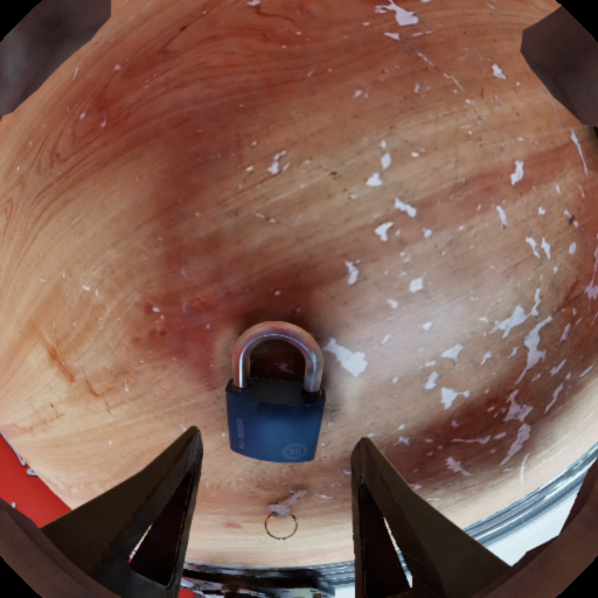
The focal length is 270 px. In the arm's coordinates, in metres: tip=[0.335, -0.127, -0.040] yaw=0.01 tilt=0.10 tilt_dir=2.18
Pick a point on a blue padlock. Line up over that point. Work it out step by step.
Blue padlock: at (262, 417)
Where the gripper would land: (280, 439)
Error right in the image ≈ -0.008 m
Error up in the image ≈ 0.011 m
Image right, in the arm's axes = (cos(yaw), sin(yaw)) = (cos(0.01), sin(0.01)) = (1.000, 0.010)
Image up, in the arm's axes = (-sin(yaw), cos(yaw)) = (-0.010, 1.000)
Move = error right × image right + error up × image up = -0.008 × (1.000, 0.010) + 0.011 × (-0.010, 1.000) = (-0.008, 0.011) m
New position = tip + move = (0.335, -0.127) + (-0.008, 0.011) = (0.327, -0.116) m
Distance to move = √((-0.008)² + 0.011²) = 0.014 m
Lined up before moving (within 0.02 m)? 0.014 < 0.02, so yes
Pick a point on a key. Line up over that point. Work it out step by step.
Key: at (286, 503)
Where the gripper would land: (280, 439)
Error right in the image ≈ 0.005 m
Error up in the image ≈ -0.075 m
Image right, in the arm's axes = (cos(yaw), sin(yaw)) = (cos(0.01), sin(0.01)) = (1.000, 0.010)
Image up, in the arm's axes = (-sin(yaw), cos(yaw)) = (-0.010, 1.000)
Move = error right × image right + error up × image up = 0.005 × (1.000, 0.010) + (-0.075) × (-0.010, 1.000) = (0.006, -0.075) m
New position = tip + move = (0.335, -0.127) + (0.006, -0.075) = (0.341, -0.202) m
Distance to move = √(0.006² + (-0.075)²) = 0.075 m
Lined up before moving (within 0.02 m)? 0.075 ≥ 0.02, so no
